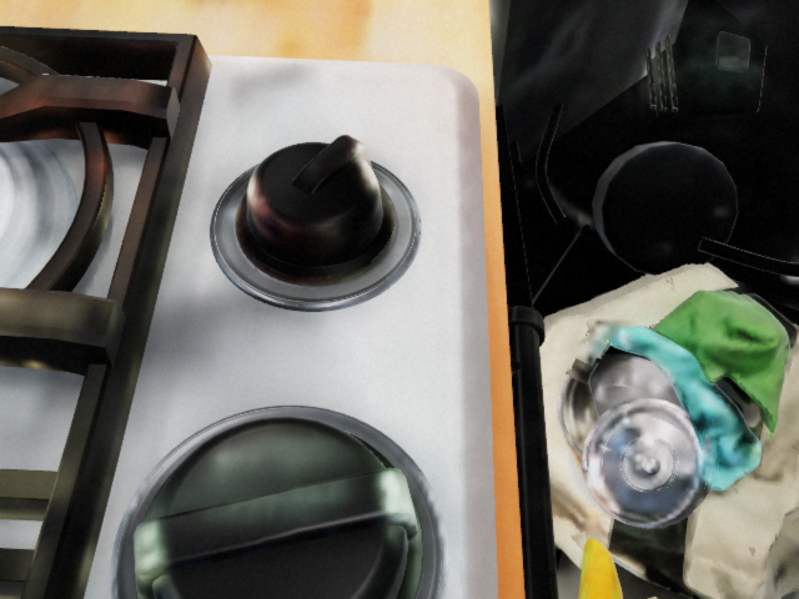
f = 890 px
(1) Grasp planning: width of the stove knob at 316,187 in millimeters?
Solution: 38 millimetres.
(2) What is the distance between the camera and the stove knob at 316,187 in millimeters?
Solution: 202 millimetres.
